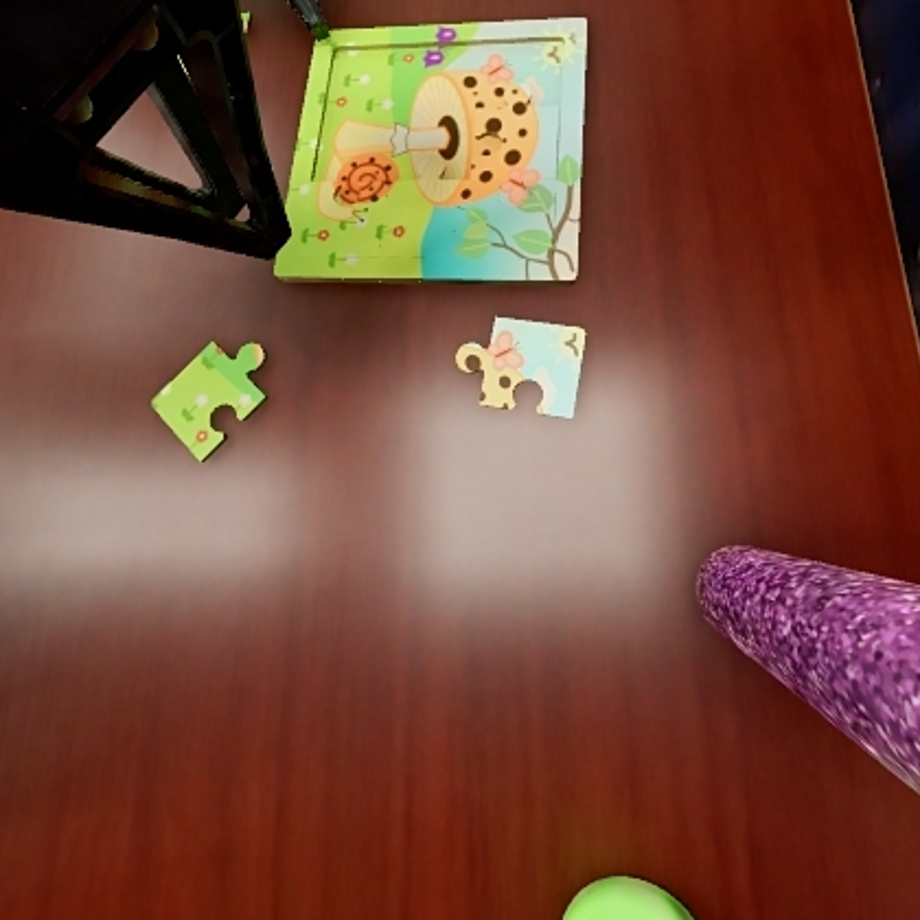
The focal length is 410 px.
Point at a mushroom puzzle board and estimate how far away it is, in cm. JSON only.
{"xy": [377, 73], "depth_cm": 21.5}
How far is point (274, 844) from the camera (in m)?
0.158
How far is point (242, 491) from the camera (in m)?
0.184
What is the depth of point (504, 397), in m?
0.178
